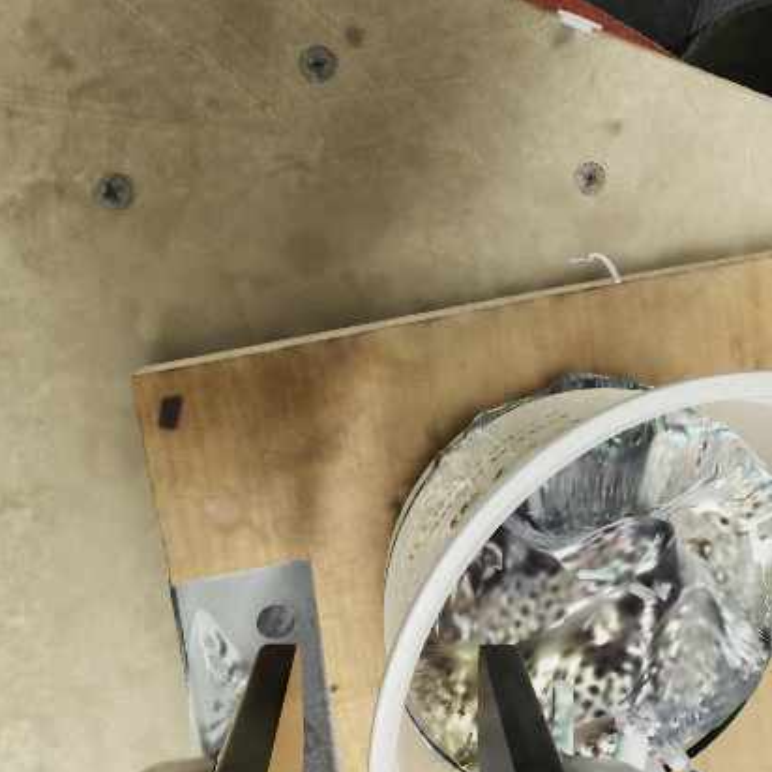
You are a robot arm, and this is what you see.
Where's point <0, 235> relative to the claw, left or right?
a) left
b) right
a
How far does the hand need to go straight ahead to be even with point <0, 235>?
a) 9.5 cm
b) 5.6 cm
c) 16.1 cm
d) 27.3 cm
b
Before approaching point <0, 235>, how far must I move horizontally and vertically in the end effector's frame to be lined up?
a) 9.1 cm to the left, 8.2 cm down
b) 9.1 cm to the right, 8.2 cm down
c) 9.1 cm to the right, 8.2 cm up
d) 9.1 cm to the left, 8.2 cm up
d
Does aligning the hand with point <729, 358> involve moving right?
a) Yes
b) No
a
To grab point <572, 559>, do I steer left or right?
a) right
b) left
a
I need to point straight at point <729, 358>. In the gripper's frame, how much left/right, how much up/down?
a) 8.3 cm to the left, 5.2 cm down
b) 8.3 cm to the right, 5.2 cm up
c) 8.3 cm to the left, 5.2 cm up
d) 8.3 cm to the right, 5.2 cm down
b
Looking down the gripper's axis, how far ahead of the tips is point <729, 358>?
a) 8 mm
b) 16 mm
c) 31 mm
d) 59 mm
d
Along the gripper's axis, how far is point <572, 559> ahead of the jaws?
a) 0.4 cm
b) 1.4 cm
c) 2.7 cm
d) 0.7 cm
c
